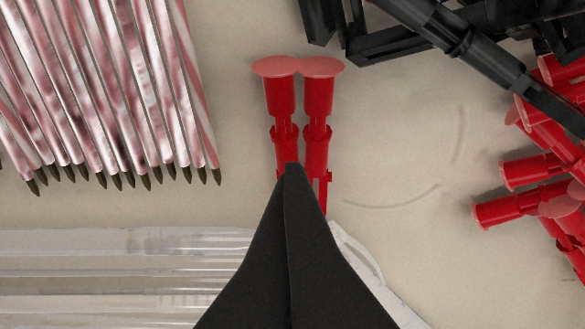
Out of the red push button at x=319, y=79 and the black push button at x=487, y=58, which is closer in?
Answer:
The black push button
Would you say the ink refill at x=7, y=111 sits under 8 cm away from the camera?
Answer:
No
Estimate, in the real 3D scene, the distance from the clear pen barrel at x=71, y=236 to the black push button at x=487, y=58.
Answer:
About 12.6 cm
In terms of depth, which comes first from the camera: the point at x=534, y=52 or the clear pen barrel at x=71, y=236?
Answer:
The point at x=534, y=52
depth of the point at x=63, y=188
Answer:
About 17.7 cm
Please estimate how far the ink refill at x=7, y=111 lies from the red push button at x=319, y=79.
Answer:
About 7.5 cm
Compute the depth of the point at x=56, y=224 in camera coordinates.
Answer:
About 18.9 cm
Could you figure out which of the point at x=498, y=239 and the point at x=35, y=120 is farther away?
Answer:
The point at x=498, y=239
